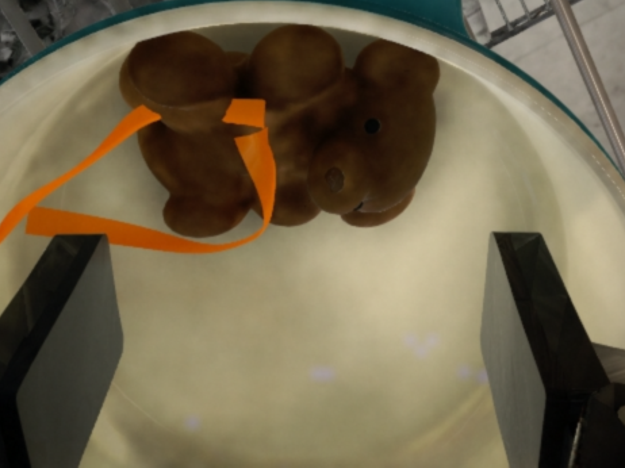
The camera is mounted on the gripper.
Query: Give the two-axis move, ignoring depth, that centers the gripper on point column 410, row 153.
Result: 19 mm right and 11 mm up
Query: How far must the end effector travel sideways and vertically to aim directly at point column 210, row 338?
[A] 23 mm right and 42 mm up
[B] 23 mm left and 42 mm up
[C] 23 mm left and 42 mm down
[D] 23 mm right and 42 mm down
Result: [C] 23 mm left and 42 mm down
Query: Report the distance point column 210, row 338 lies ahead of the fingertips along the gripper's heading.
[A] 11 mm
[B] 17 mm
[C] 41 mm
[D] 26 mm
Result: [C] 41 mm
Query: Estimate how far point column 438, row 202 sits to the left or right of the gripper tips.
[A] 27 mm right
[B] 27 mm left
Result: [A] 27 mm right
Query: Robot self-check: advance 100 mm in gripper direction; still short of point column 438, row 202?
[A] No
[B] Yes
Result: [A] No
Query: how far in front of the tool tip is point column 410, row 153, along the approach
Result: 24 mm
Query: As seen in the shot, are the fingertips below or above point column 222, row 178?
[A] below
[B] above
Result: [A] below
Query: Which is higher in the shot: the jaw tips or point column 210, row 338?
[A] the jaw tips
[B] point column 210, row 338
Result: [A] the jaw tips
